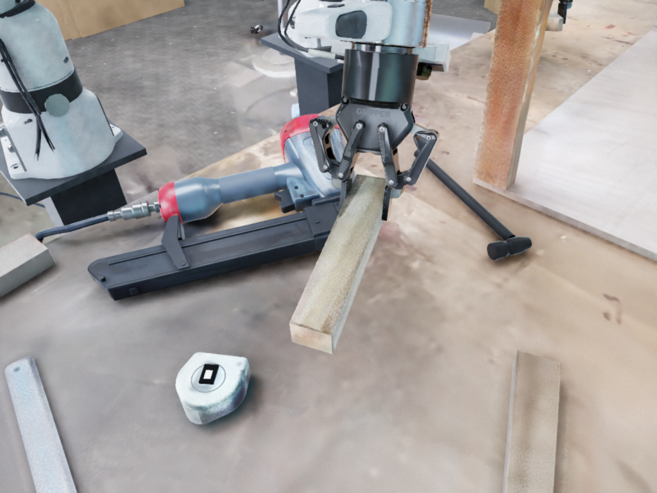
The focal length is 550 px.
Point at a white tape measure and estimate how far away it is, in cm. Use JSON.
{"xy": [220, 395], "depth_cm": 53.1}
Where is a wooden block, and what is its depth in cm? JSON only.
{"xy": [335, 285], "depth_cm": 51.3}
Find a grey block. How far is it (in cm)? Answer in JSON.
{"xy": [15, 259], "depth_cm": 69.7}
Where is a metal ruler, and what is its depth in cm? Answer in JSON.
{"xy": [42, 449], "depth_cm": 52.7}
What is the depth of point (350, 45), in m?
0.632
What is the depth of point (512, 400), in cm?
51.6
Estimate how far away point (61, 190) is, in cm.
85.3
